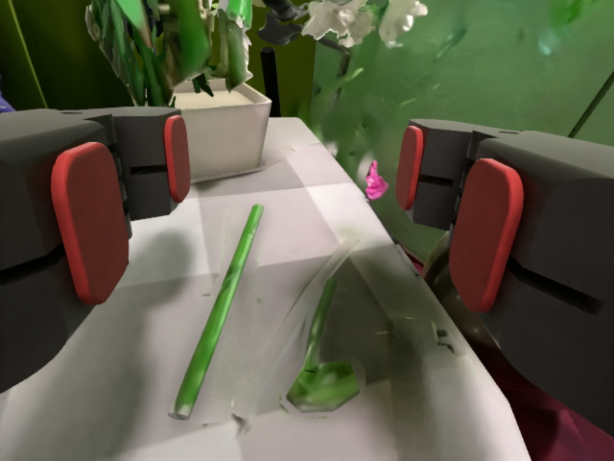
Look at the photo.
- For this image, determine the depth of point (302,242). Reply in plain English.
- Close to 213 millimetres.
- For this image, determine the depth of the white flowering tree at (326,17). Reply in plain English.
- Close to 317 millimetres.
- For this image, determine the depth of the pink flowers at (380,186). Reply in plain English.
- Close to 540 millimetres.
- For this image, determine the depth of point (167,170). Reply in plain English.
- Close to 131 millimetres.
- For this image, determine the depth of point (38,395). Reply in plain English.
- Close to 129 millimetres.
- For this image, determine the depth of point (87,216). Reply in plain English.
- Close to 70 millimetres.
